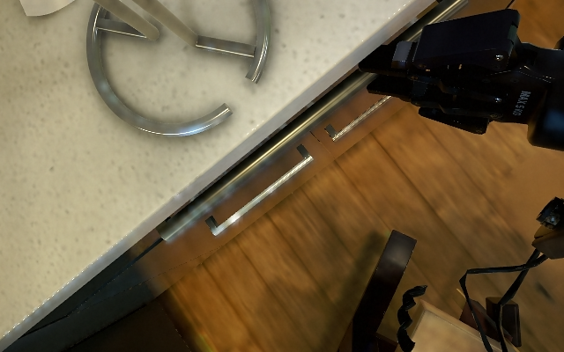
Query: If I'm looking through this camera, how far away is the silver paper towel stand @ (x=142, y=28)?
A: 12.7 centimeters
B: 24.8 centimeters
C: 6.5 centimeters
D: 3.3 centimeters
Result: B
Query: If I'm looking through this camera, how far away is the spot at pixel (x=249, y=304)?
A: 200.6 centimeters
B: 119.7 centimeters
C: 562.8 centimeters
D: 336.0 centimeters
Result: B
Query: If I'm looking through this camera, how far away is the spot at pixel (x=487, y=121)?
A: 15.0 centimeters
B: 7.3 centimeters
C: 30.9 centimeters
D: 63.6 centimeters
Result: C
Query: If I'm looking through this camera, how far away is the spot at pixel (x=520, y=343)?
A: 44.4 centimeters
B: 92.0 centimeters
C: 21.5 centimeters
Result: A
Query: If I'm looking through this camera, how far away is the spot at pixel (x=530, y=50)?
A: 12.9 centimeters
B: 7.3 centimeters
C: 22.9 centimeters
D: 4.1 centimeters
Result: C
